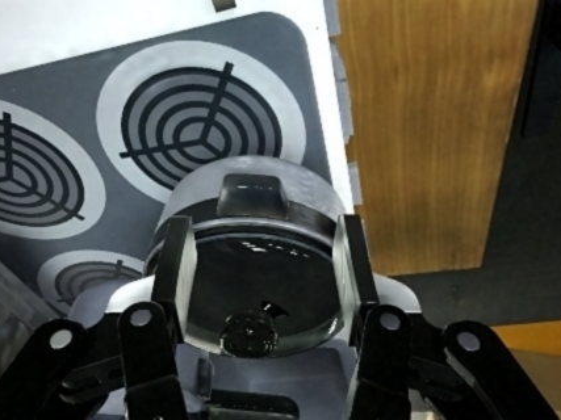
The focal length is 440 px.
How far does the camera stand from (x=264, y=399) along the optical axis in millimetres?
330

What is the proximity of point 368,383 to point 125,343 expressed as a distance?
0.188 feet

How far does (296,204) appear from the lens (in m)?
0.222

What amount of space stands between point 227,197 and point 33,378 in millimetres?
119

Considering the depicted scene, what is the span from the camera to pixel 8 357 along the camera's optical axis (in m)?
0.329

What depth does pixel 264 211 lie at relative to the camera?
0.681ft

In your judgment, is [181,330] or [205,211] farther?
[205,211]

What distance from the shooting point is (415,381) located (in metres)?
0.117

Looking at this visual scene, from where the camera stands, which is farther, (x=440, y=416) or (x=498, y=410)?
(x=440, y=416)

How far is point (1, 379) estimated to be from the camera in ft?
0.315

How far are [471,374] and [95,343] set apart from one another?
92 mm

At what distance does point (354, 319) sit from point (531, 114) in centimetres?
118.1

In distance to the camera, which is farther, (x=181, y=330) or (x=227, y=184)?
(x=227, y=184)

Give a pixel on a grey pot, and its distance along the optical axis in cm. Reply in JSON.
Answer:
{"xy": [272, 189], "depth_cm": 19.8}

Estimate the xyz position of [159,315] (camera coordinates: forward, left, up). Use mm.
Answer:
(111, 31, -27)

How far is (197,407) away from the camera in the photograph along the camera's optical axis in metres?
0.304

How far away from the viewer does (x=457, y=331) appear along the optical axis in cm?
10.9

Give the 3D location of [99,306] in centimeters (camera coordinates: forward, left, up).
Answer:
(31.7, 13.3, -7.1)
